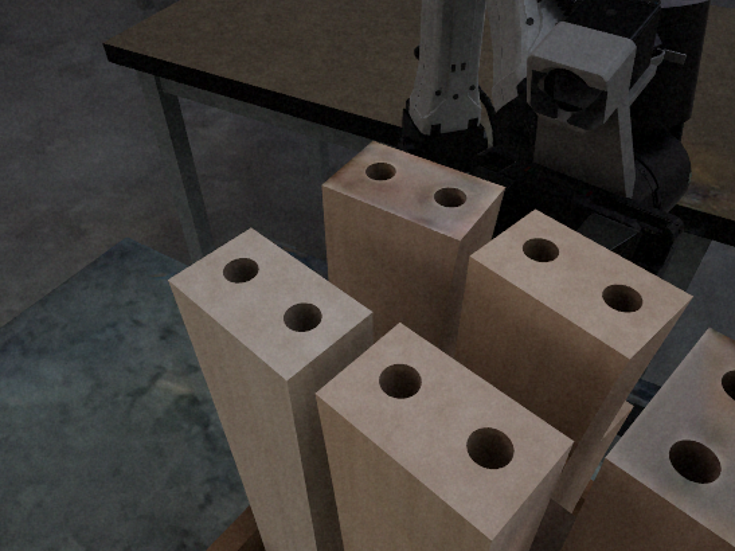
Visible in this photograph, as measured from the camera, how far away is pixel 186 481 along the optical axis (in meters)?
0.541

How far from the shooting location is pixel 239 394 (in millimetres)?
174

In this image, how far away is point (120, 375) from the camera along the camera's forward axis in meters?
0.621

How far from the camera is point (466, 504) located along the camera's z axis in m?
0.121

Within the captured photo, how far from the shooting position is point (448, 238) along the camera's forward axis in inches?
6.91

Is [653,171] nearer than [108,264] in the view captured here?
Yes

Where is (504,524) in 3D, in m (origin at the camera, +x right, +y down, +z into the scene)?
(0.025, 0.046, 0.118)

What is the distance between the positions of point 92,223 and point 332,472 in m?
2.025

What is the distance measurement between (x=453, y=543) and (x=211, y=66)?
3.937ft

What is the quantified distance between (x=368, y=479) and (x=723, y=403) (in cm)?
7.7

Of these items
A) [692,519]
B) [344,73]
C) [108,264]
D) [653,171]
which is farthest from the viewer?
[344,73]

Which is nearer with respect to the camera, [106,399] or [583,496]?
[583,496]

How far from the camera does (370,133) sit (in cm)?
107.8

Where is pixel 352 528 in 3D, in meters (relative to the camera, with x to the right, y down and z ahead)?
(-0.004, 0.070, 0.173)

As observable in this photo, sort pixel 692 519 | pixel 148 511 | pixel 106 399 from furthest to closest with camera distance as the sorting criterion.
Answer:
1. pixel 106 399
2. pixel 148 511
3. pixel 692 519

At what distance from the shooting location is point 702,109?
1.057 metres

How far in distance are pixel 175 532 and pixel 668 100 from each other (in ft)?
1.528

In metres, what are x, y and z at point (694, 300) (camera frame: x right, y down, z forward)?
(0.866, 0.067, 1.720)

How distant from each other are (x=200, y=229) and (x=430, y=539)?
1573 mm

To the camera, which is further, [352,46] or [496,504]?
[352,46]

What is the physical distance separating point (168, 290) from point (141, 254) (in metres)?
0.076

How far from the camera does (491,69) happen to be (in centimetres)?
116.7

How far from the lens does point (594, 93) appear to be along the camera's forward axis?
0.847 ft
